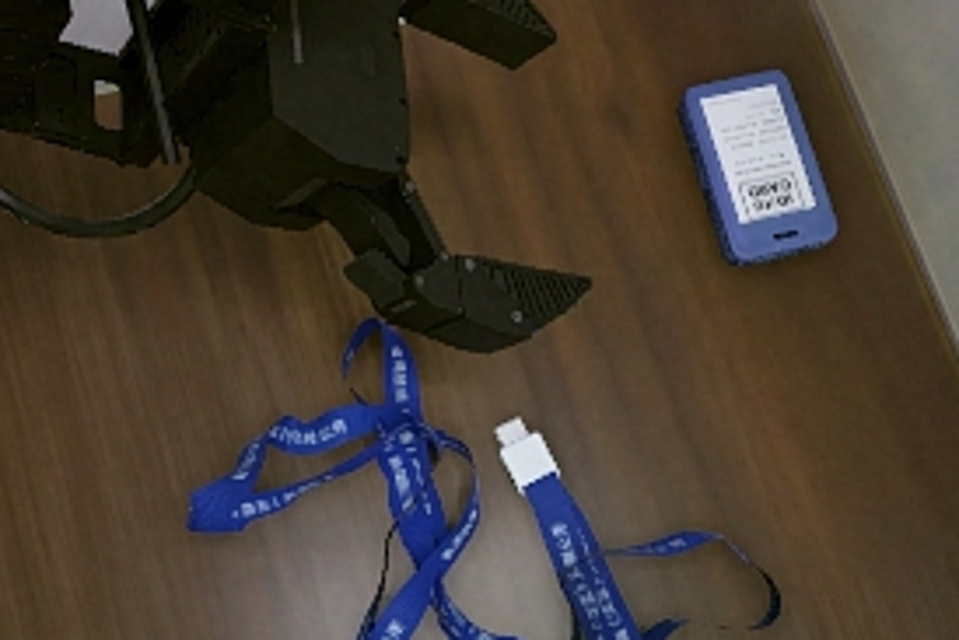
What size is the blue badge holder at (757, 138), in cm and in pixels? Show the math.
Physical span ≈ 10.8 cm
Edges: (731, 81), (787, 247)
Span in pixels = √((787 − 731)² + (247 − 81)²) = 175 px
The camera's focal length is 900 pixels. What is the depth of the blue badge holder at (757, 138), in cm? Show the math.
Distance = focal length × physical span / span in pixels = 900 × 10.8 / 175 = 55.5 cm
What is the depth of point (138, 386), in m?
0.500
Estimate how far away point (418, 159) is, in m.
0.537
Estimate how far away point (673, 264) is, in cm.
53.9
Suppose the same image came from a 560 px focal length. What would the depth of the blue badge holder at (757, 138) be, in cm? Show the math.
Distance = focal length × physical span / span in pixels = 560 × 10.8 / 175 = 34.6 cm
